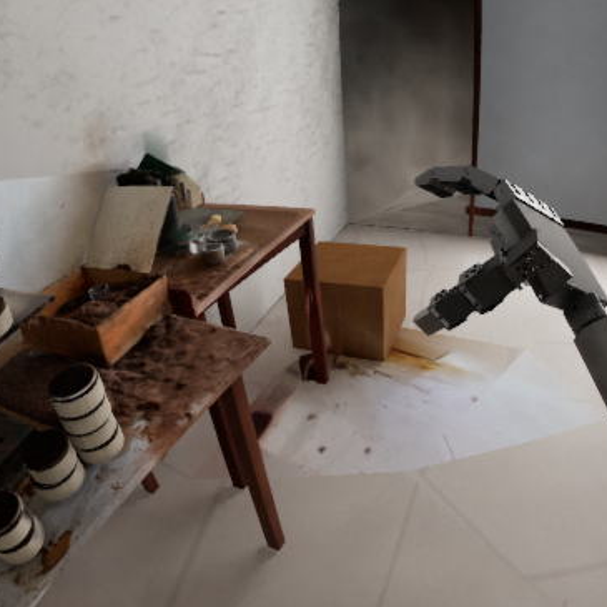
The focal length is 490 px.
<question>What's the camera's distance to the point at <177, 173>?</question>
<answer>I'd estimate 1.50 m.</answer>
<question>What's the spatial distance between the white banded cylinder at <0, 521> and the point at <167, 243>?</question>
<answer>It's about 1.03 m.</answer>
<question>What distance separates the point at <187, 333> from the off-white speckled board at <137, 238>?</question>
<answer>~0.41 m</answer>
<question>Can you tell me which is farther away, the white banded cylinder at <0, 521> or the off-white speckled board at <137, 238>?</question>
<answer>The off-white speckled board, it's more distant.</answer>
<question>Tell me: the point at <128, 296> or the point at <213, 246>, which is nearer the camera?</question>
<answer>The point at <128, 296> is in front.</answer>
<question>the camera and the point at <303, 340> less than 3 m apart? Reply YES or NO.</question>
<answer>YES</answer>
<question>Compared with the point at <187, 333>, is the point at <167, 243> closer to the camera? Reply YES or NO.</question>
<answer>NO</answer>
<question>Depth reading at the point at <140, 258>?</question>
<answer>The depth is 1.32 m.</answer>
